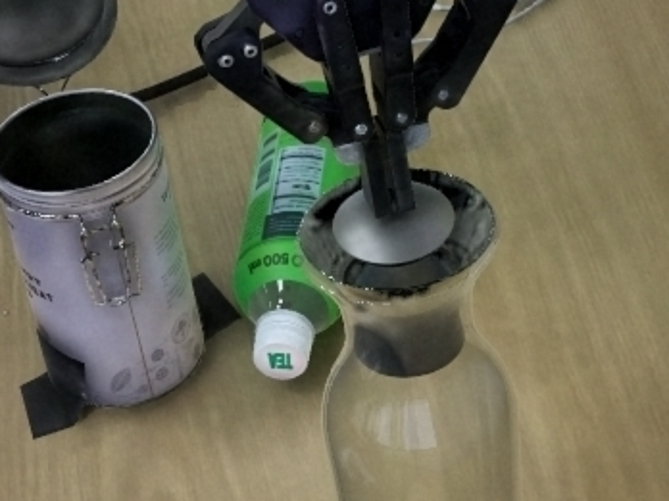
For the silver round disc located at column 418, row 240 and the pink canister located at column 87, row 202, which is farther from the camera?
Answer: The pink canister.
For the spot at pixel column 110, row 6 and the spot at pixel column 191, row 148, which is farther from the camera?
Answer: The spot at pixel column 191, row 148.
For the spot at pixel column 470, row 196 and the black tape located at column 49, row 417, which is farther from the camera?
Answer: The black tape located at column 49, row 417.
Based on this photo, what's the distance between the silver round disc located at column 418, row 240 and the black tape located at column 49, row 417?
Answer: ~0.4 m.
i need the depth for the spot at pixel column 646, row 311
Answer: ~1.2 m.
how about the spot at pixel column 508, row 119, is it farther than 3.1 m from the camera
Answer: No.
How far is the spot at pixel column 252, row 333 from where the picture was taken?
Answer: ~1.2 m.
Camera distance of the spot at pixel column 552, row 258?
Answer: ~1.3 m.
